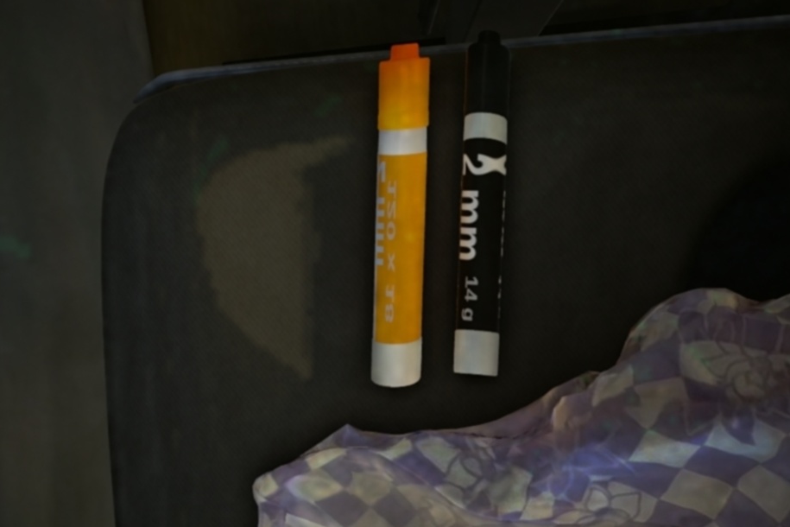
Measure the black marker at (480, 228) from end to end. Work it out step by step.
True size: about 12.3 cm
Opposite edges: (475, 373), (489, 30)
Size in pixels = sqrt((489 - 475)^2 + (373 - 30)^2) = 343 px
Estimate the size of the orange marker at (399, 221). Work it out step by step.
True size: about 9.4 cm
Opposite edges: (395, 386), (402, 129)
Size in pixels = sqrt((402 - 395)^2 + (386 - 129)^2) = 257 px
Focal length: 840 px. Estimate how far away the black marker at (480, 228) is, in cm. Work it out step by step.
Distance = focal length * true size / size in pixels = 840 * 12.3 / 343 = 30.1 cm
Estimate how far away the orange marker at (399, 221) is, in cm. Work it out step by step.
Distance = focal length * true size / size in pixels = 840 * 9.4 / 257 = 30.7 cm
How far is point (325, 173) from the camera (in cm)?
31.9
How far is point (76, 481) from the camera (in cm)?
60.7
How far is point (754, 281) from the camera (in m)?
0.291
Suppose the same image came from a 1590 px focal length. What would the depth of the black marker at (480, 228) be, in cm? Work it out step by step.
Distance = focal length * true size / size in pixels = 1590 * 12.3 / 343 = 57.0 cm
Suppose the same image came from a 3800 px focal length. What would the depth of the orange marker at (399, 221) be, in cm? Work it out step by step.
Distance = focal length * true size / size in pixels = 3800 * 9.4 / 257 = 139.0 cm
